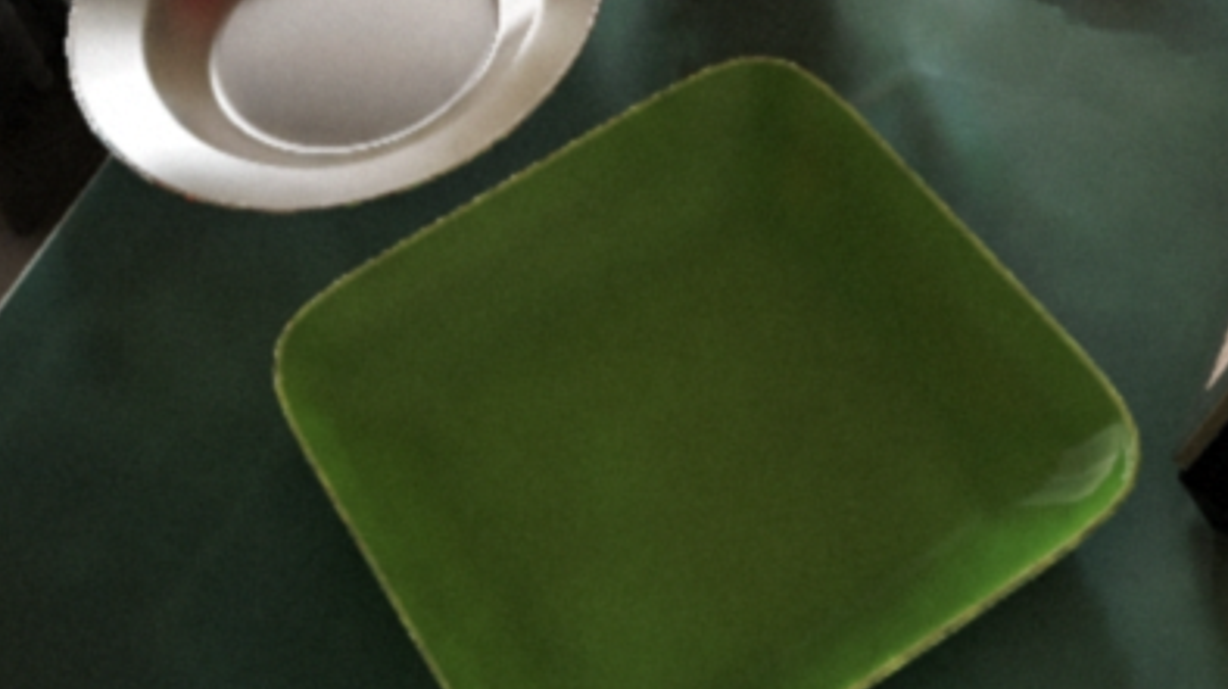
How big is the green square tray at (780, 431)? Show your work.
True size ≈ 21.3 cm
Edges: (399, 615), (984, 249)
Size in the image = √((984 - 399)² + (615 - 249)²) = 690 px
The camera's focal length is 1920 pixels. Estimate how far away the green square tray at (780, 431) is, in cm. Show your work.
Distance from the camera = focal length × true size / size in the image = 1920 × 21.3 / 690 = 59.3 cm
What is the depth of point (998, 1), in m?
0.706
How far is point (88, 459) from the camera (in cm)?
65.2
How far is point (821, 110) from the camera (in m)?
0.646
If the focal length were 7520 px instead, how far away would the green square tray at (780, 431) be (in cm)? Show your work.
Distance from the camera = focal length × true size / size in the image = 7520 × 21.3 / 690 = 232.1 cm
